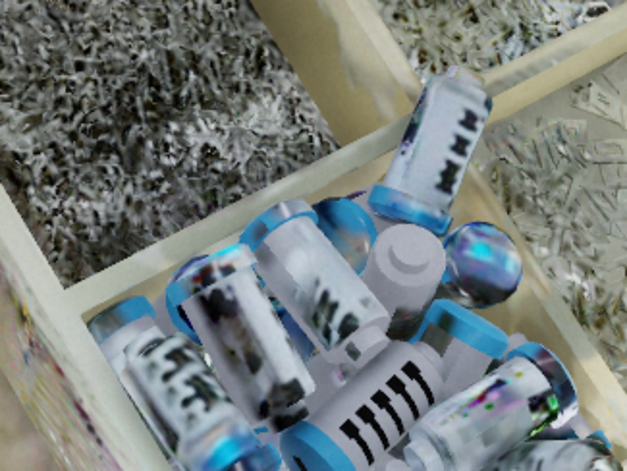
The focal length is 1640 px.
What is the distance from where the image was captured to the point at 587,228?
372 millimetres

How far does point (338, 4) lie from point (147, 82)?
42 millimetres

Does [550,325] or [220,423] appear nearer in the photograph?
[220,423]

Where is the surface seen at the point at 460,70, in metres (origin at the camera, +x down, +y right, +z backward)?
(-0.032, 0.028, -0.315)

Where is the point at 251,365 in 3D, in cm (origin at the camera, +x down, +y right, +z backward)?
(2.2, -1.0, -27.8)

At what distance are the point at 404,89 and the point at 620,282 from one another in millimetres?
75

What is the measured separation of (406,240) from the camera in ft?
0.97

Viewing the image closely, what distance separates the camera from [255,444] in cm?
27.6

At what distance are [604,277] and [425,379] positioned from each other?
0.302 feet

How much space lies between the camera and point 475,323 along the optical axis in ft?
1.00

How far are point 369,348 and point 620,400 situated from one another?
0.189 ft

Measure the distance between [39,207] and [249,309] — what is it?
57mm

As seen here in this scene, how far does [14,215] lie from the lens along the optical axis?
0.929ft

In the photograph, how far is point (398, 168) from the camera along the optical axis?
31.1cm

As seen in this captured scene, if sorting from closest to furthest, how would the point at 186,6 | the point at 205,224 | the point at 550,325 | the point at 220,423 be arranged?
the point at 220,423, the point at 205,224, the point at 550,325, the point at 186,6

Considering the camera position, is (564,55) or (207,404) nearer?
(207,404)

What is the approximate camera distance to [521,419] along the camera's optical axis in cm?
29.7

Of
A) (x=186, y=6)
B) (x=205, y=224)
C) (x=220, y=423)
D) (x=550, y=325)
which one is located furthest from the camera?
(x=186, y=6)

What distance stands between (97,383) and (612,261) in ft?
0.45

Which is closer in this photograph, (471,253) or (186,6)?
(471,253)

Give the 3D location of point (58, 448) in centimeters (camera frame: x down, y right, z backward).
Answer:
(4.0, -4.8, -30.7)

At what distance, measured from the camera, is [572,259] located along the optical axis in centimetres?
36.2

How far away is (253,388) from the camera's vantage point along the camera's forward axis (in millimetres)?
278
